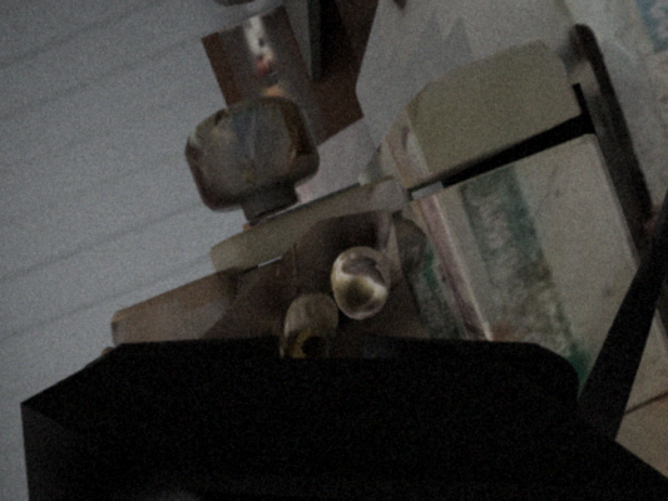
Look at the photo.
Which one is deeper in the image, the dark grey strip @ (619, 366) or the spot at pixel (564, 343)? Answer: The spot at pixel (564, 343)
Who's closer to the camera, the handwheel @ (241, 167) or the spot at pixel (352, 128)? Answer: The handwheel @ (241, 167)
What is the depth value of the spot at pixel (236, 317)? [mm] Answer: 147 millimetres
How far does the camera sit from the spot at pixel (568, 159)? [mm] Answer: 157 millimetres
What's the camera depth reading for the spot at pixel (401, 328)? [mm] Answer: 180 millimetres
Which is closer: the spot at pixel (158, 480), the spot at pixel (391, 322)? Answer: The spot at pixel (158, 480)
Give me the direct distance from the handwheel @ (241, 167) to the spot at pixel (401, 328). [mm] Answer: 145 millimetres
